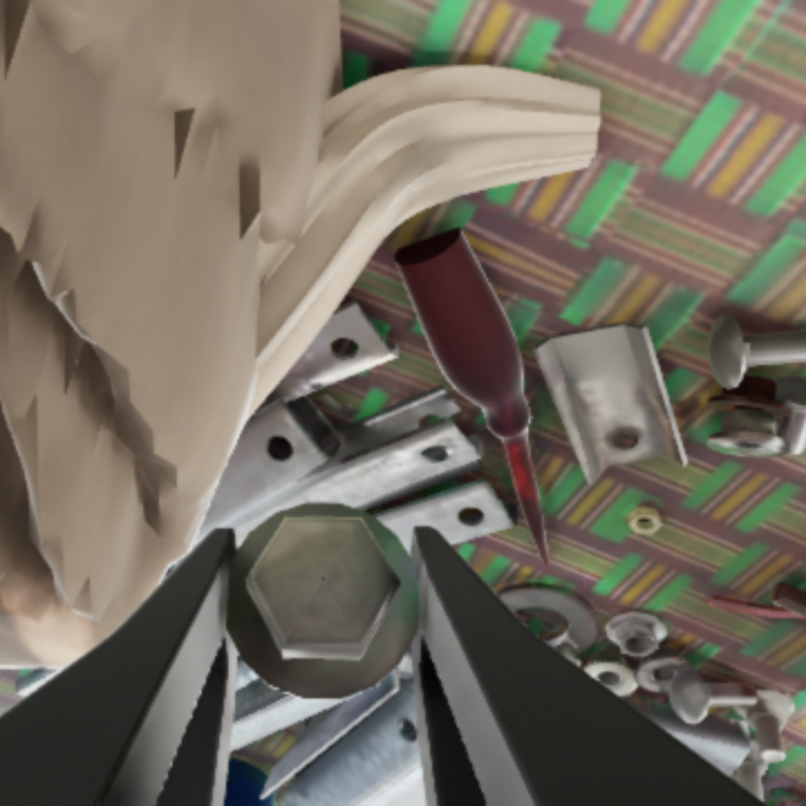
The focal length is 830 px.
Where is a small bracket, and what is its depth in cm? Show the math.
Pixel: (612, 388)
Edges: (562, 416), (664, 386)
Apparent span = sqrt((664 - 562)^2 + (416 - 386)^2) = 106 px
Physical span ≈ 3.7 cm
Distance from the camera = focal length * physical span / apparent span = 830 * 3.7 / 106 = 29.0 cm
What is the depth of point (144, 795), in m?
0.07
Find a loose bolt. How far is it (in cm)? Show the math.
Pixel: (717, 695)
Edges: (669, 696), (756, 696)
Apparent span = 756 - 669 = 87 px
Physical span ≈ 4.2 cm
Distance from the camera = focal length * physical span / apparent span = 830 * 4.2 / 87 = 40.1 cm
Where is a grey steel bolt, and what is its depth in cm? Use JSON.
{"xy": [802, 343], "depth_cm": 26.9}
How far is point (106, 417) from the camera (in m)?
0.16
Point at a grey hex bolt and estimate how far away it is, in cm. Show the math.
Pixel: (341, 589)
Edges: (322, 501), (322, 700)
Apparent span = 700 - 501 = 199 px
Physical span ≈ 2.5 cm
Distance from the camera = focal length * physical span / apparent span = 830 * 2.5 / 199 = 10.4 cm
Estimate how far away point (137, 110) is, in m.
0.17
